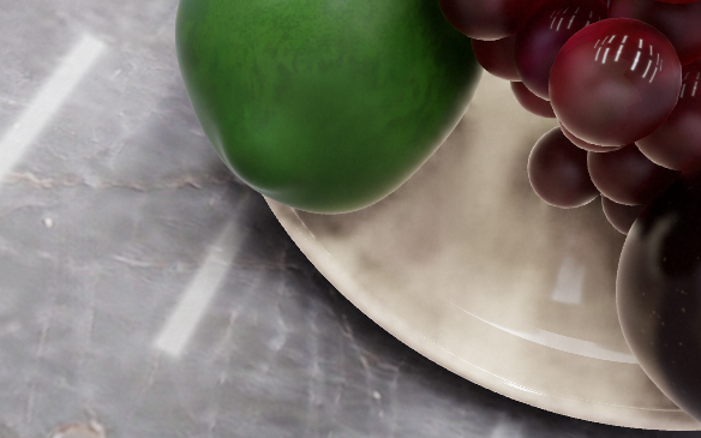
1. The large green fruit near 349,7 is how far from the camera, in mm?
It's about 120 millimeters away.
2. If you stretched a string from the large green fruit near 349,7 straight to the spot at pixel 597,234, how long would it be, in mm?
It's about 92 millimeters.
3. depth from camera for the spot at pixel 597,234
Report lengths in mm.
Approximately 176 millimeters.
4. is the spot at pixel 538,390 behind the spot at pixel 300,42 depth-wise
Yep
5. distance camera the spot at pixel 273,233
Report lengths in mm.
Around 178 millimeters.
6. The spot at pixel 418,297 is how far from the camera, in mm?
Its depth is about 162 millimeters.
